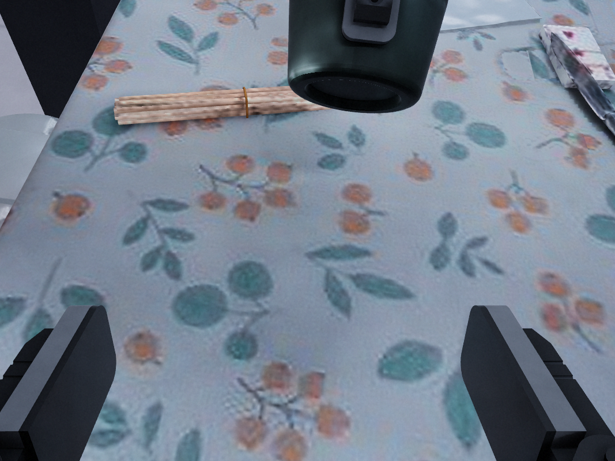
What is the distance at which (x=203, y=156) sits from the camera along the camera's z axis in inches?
15.53

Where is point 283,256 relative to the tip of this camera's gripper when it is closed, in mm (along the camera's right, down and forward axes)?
(-12, -4, 228)

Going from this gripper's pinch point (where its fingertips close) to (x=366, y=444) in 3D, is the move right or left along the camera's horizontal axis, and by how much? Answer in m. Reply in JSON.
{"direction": "right", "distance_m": 0.039}

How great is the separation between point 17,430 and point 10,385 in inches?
0.67

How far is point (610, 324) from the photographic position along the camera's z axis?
353mm

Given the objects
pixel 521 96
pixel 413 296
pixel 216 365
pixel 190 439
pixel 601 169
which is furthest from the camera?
pixel 521 96

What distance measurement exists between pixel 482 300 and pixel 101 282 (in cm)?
26.0

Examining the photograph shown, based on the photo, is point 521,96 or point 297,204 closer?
point 297,204

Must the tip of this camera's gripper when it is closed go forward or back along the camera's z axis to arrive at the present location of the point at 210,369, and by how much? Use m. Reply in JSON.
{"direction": "forward", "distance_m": 0.178}

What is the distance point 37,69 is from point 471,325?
810mm

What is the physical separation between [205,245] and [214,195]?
0.148 ft

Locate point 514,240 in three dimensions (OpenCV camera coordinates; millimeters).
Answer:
(156, 7, 384)

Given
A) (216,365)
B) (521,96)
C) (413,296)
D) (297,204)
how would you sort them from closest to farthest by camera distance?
(216,365) < (413,296) < (297,204) < (521,96)

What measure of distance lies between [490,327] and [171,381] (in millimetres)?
235

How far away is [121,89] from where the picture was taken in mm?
425

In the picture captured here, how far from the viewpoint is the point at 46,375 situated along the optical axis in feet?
0.301

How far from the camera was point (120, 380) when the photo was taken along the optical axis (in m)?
0.294

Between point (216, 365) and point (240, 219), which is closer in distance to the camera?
point (216, 365)

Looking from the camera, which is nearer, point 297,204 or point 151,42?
point 297,204

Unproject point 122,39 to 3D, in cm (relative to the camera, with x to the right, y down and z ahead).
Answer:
(-17.3, -17.8, 46.0)

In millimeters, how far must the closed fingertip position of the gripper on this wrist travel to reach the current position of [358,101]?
174

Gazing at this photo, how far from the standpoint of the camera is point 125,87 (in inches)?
16.81

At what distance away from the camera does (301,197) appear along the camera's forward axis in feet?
1.257

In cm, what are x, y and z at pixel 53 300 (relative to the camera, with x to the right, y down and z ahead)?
(-16.3, 4.5, 31.6)

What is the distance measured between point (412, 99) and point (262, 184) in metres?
0.171

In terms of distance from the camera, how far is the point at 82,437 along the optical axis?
0.336 feet

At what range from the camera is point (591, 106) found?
46.2 centimetres
